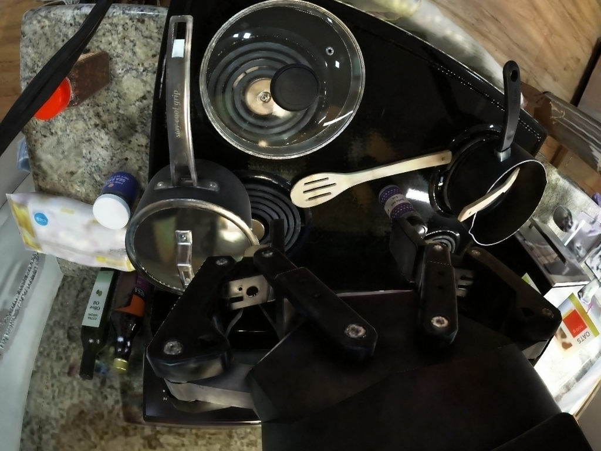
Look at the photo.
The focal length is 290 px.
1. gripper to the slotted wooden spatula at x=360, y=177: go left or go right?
Right
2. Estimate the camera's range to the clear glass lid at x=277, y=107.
Approx. 317 mm
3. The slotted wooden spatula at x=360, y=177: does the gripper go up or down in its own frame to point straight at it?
Down
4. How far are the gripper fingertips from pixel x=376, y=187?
Approx. 355 mm
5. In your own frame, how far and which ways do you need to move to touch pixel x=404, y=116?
Right: 157 mm, then up: 60 mm, then forward: 287 mm
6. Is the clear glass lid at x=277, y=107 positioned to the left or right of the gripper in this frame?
Left
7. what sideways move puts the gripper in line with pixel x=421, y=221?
Right: 177 mm
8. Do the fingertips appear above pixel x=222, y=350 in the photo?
Yes
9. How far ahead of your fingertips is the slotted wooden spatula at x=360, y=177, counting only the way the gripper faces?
Approx. 302 mm
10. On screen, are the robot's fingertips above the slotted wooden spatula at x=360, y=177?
No
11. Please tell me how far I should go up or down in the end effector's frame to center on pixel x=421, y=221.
Down: 94 mm
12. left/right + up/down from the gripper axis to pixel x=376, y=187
Right: 129 mm, then down: 69 mm
